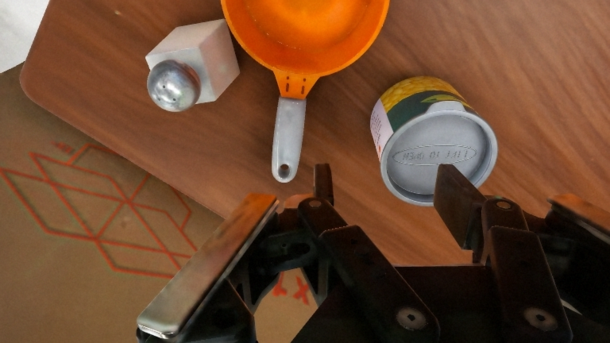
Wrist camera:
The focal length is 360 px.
<question>How far does the point at (488, 191) sit from the white block-shaped container at (176, 71)?
(A) 15in
(B) 10in</question>
<answer>B</answer>
<question>what is distance of the point at (11, 330) to the camera
(A) 8in
(B) 5in</question>
<answer>A</answer>
<question>Based on this photo, what's the distance between the point at (449, 71) and the point at (291, 309)?
(A) 4in
(B) 10in</question>
<answer>B</answer>
<question>I need the actual distance from the point at (538, 341) to the point at (21, 36), not the on-screen one.
(A) 139in
(B) 84in
(C) 50in</question>
<answer>C</answer>
<question>is the point at (21, 36) closer than 30in to the camera
(A) No
(B) Yes</question>
<answer>A</answer>
<question>Quick one: the point at (538, 341) or the white block-shaped container at (176, 71), which is farther out from the camera?
(A) the white block-shaped container at (176, 71)
(B) the point at (538, 341)</question>
<answer>A</answer>
